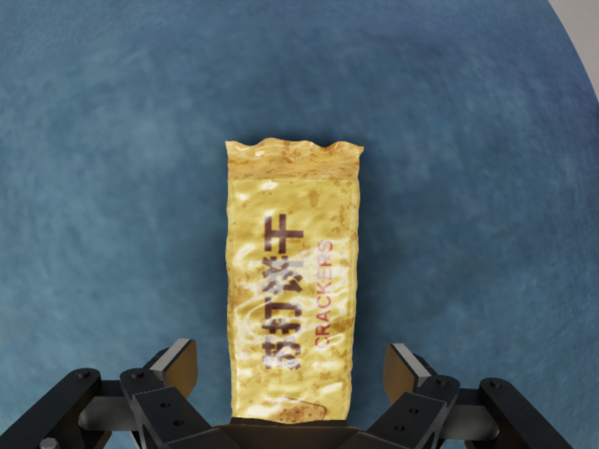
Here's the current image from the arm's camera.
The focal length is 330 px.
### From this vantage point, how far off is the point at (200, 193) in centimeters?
16.9 centimetres.

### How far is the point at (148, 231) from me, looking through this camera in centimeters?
16.8 centimetres.

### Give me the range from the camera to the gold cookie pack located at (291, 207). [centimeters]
13.3 centimetres.

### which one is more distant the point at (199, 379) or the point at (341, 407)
The point at (199, 379).

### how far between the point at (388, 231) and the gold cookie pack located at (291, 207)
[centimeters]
6.4 centimetres.

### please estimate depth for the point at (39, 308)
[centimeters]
16.7 centimetres.

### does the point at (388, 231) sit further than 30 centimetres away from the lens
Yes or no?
No.

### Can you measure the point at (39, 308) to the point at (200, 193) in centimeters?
14.2 centimetres.

